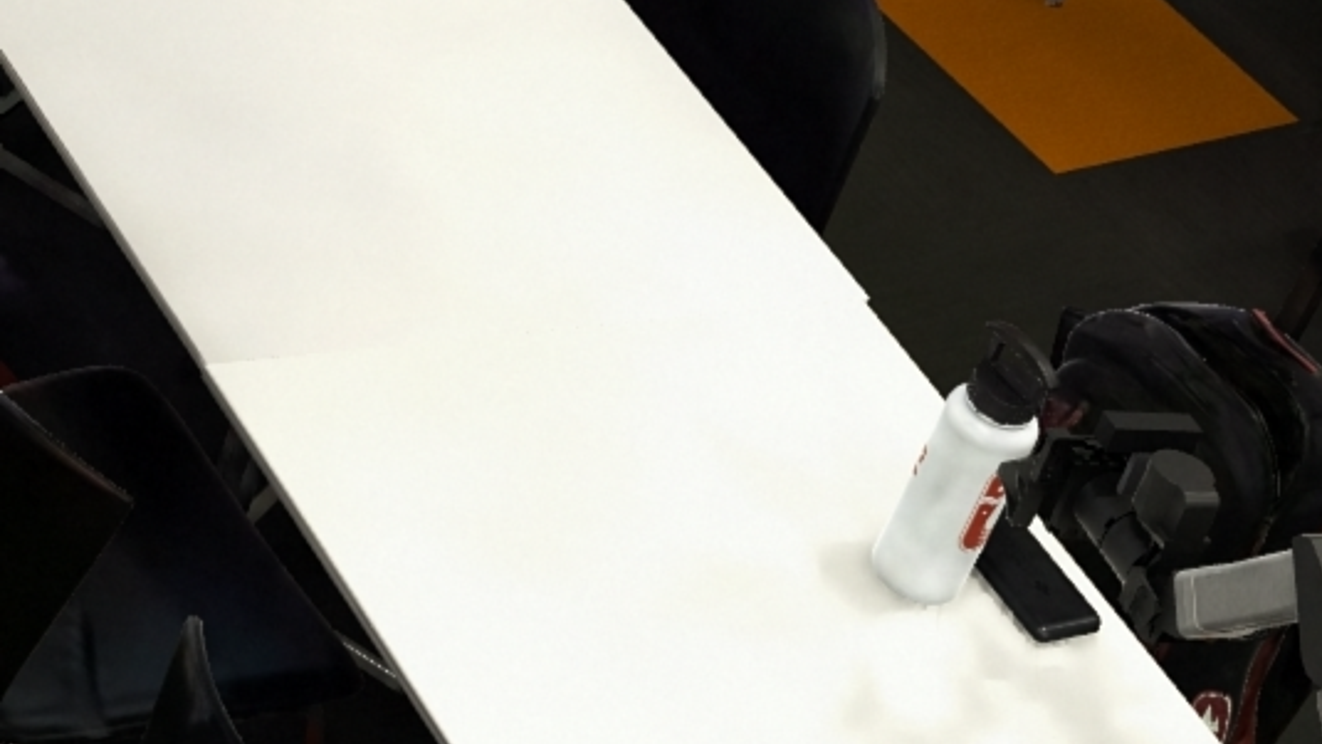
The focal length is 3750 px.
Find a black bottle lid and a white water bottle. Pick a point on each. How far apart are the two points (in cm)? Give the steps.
Black bottle lid: at (989, 379), depth ≈ 339.1 cm
White water bottle: at (905, 562), depth ≈ 347.5 cm
Offset across the image ≈ 18.6 cm
Depth offset = 347.5 − 339.1 = 8.4 cm
Total distance = √(offset across the image² + depth offset²) = √(18.6² + 8.4²) = 20.4 cm
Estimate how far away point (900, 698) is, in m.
3.380
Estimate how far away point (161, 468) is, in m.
3.630
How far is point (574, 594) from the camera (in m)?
3.318
